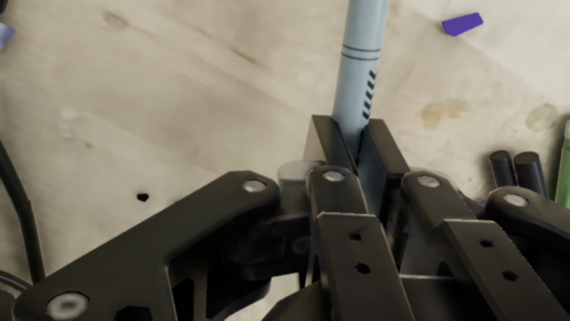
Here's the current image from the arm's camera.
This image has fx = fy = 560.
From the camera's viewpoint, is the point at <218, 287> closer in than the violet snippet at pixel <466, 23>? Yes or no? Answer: yes
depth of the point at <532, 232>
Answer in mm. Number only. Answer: 119
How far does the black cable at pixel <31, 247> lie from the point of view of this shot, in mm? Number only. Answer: 218
